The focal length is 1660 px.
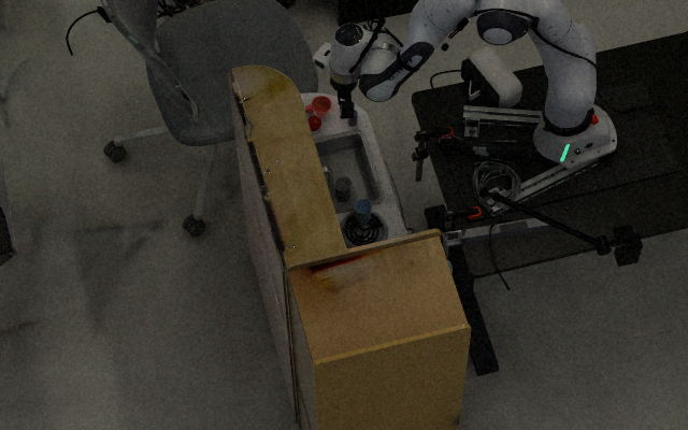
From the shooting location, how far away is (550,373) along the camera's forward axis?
16.358ft

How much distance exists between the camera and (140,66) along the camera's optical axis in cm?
555.2

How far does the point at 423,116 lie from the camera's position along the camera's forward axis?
4611 millimetres

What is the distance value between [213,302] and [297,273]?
1.129m

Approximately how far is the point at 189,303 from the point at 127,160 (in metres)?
0.563

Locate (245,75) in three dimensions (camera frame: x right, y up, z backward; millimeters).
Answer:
(-257, 364, -4344)

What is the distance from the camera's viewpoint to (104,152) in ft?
17.521

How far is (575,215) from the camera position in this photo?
4448 millimetres

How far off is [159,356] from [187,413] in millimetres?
208

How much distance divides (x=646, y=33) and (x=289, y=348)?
1.892 metres

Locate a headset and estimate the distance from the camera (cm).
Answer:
[495, 71], 456.7 cm

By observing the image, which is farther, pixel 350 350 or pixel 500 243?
pixel 500 243

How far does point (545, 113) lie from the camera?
435.7 centimetres

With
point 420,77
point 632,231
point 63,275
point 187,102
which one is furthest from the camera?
point 420,77

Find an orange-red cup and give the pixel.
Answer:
(323,109)

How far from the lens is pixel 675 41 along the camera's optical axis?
186.19 inches

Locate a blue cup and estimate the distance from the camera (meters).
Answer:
(361, 206), 4.580 meters

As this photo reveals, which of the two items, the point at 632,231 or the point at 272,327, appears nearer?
the point at 632,231

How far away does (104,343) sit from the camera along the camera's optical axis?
5.050 metres

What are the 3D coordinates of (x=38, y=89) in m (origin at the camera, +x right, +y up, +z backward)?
(-1.013, 0.415, -5.510)

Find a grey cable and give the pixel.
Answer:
(497, 167)
